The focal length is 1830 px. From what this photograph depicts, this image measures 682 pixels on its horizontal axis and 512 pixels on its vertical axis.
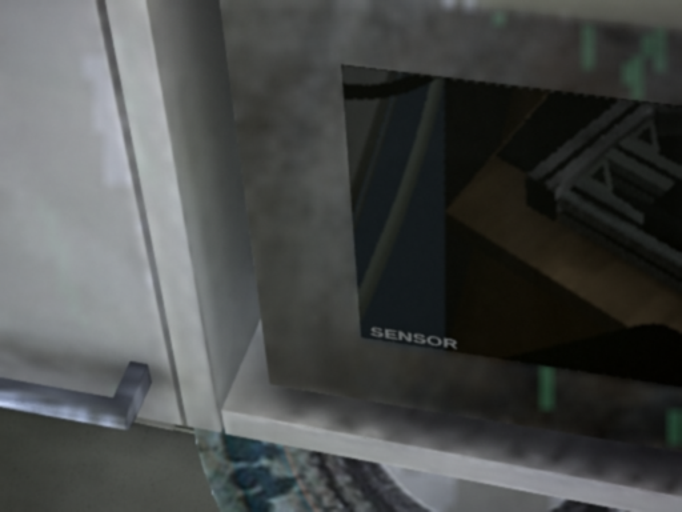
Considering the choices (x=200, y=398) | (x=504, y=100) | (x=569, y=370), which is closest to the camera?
(x=504, y=100)

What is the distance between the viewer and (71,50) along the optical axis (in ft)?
2.452

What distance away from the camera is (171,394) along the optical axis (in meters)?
0.901

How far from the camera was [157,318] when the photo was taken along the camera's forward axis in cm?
86.0

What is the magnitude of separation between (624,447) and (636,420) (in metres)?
0.041

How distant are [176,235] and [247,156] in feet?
0.204

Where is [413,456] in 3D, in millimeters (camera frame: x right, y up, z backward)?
(35, -96, -881)

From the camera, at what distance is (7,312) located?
2.925ft

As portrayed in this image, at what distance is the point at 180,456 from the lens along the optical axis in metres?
1.533

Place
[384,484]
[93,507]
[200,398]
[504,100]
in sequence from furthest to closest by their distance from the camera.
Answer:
[93,507] → [384,484] → [200,398] → [504,100]

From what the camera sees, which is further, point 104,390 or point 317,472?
point 317,472

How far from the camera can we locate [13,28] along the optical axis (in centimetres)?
74.8

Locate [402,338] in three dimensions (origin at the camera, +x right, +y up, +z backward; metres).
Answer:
(0.028, -0.037, -0.830)

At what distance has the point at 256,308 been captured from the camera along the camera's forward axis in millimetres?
937

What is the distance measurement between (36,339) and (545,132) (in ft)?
1.006

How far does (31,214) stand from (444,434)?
222 mm

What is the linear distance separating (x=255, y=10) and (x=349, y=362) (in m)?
0.205

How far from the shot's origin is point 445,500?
1.329m

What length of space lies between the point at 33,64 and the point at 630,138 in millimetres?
247

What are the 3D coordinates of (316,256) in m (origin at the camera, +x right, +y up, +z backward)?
(-0.011, 0.000, -0.806)

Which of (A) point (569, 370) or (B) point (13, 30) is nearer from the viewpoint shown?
(B) point (13, 30)

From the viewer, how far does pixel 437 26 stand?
2.280 feet
